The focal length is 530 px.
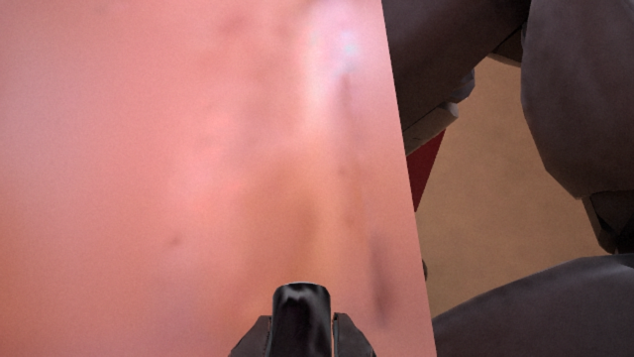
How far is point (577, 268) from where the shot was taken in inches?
8.50

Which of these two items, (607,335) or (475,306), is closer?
(607,335)

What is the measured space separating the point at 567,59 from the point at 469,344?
0.130 metres

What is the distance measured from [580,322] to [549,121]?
8.9 cm

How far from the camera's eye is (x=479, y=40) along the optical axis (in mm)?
309

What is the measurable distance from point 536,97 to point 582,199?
53mm

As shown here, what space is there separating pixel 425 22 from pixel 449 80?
0.145ft

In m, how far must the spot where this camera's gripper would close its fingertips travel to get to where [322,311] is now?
0.011

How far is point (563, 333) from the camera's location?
0.208 meters

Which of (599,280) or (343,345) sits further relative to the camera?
(599,280)

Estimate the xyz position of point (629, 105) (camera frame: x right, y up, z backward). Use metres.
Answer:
(0.112, 0.026, -0.192)

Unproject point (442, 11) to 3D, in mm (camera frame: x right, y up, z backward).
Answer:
(72, 95, -305)

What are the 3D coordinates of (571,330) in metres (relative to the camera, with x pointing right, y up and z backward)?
(0.098, -0.059, -0.206)

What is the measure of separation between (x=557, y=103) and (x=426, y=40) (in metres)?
0.105

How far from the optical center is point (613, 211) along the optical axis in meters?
0.224

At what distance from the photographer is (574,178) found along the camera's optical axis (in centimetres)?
23.8

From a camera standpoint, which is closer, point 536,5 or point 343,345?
point 343,345

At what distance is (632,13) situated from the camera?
0.635ft

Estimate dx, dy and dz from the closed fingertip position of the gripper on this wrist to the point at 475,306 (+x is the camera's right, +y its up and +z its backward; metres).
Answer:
(0.078, -0.024, -0.110)

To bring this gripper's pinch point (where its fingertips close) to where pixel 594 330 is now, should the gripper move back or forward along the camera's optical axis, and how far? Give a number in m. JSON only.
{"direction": "forward", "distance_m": 0.061}

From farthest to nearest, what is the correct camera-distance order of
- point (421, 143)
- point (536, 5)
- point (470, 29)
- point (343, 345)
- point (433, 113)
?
point (421, 143) > point (433, 113) > point (470, 29) > point (536, 5) > point (343, 345)

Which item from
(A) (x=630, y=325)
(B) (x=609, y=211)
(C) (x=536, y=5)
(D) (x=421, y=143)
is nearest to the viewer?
(A) (x=630, y=325)

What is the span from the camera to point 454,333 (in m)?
0.251

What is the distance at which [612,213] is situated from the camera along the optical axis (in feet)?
0.740

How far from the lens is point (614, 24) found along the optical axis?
0.652 feet

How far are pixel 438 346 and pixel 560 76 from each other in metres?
0.135

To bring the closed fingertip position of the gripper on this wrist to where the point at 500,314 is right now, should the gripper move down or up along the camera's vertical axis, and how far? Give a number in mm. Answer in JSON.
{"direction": "down", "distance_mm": 23}
